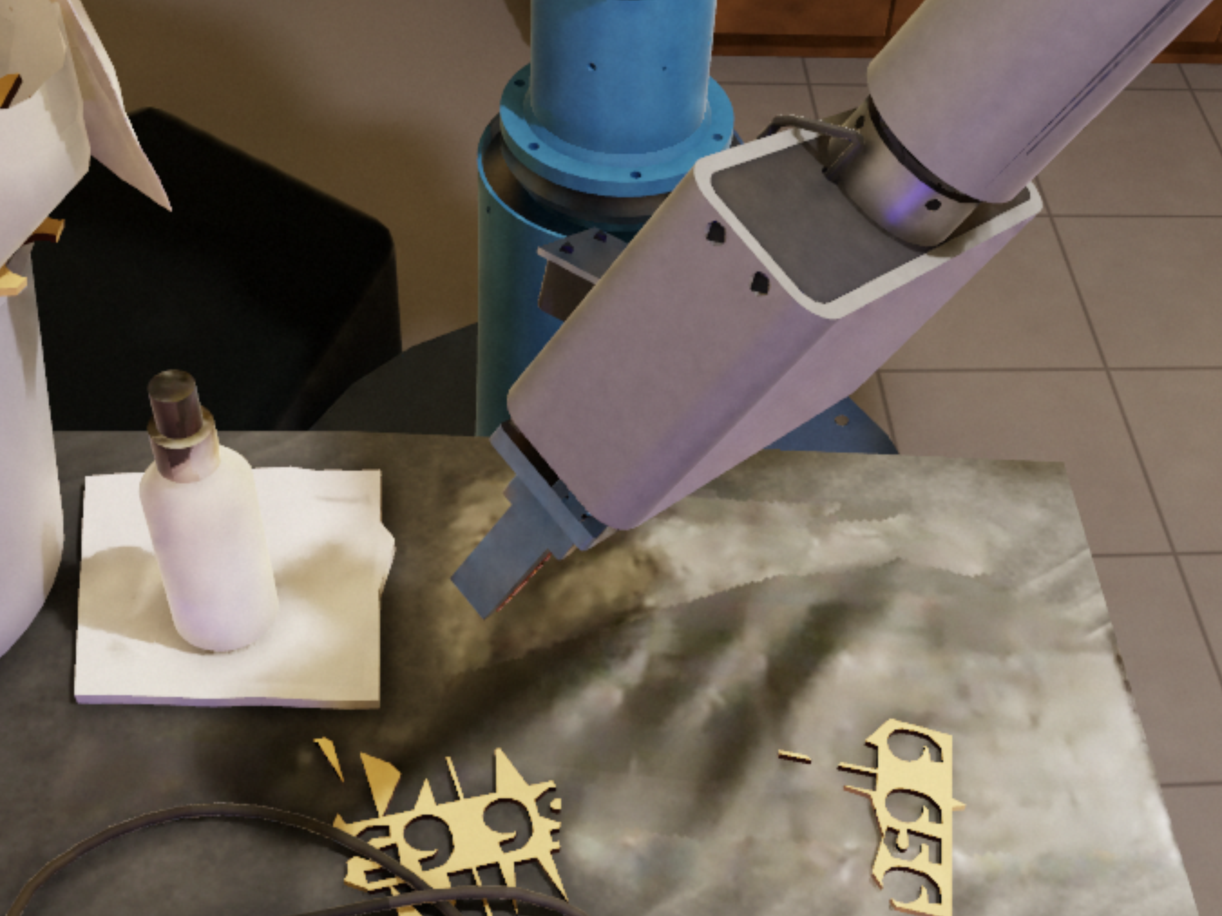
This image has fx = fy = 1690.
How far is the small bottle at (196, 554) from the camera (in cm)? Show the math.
Actual size ≈ 3.5 cm
Opposite edges: (157, 563), (265, 539)
Apparent size = √((265 - 157)² + (563 - 539)²) = 111 px
Distance = focal length × actual size / apparent size = 1690 × 3.5 / 111 = 53.3 cm
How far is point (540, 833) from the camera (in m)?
0.55
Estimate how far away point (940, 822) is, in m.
0.57
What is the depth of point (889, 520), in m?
0.67
